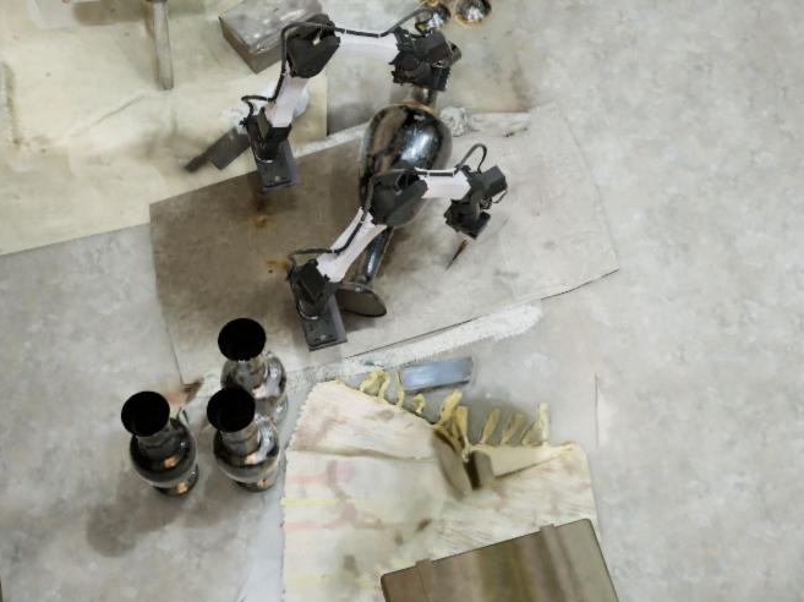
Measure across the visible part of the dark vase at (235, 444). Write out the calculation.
True span ≈ 15.1 cm
Edges: (215, 460), (269, 421)
Span in the image = sqrt((269 - 215)^2 + (460 - 421)^2) = 67 px
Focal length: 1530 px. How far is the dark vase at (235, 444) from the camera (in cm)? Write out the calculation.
Depth = focal length * true span / span in the image = 1530 * 15.1 / 67 = 344.8 cm
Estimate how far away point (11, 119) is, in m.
4.076
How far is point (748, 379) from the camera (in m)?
3.708
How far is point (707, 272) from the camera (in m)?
3.831
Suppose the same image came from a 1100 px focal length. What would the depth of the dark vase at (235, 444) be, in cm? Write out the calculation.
Depth = focal length * true span / span in the image = 1100 * 15.1 / 67 = 247.9 cm
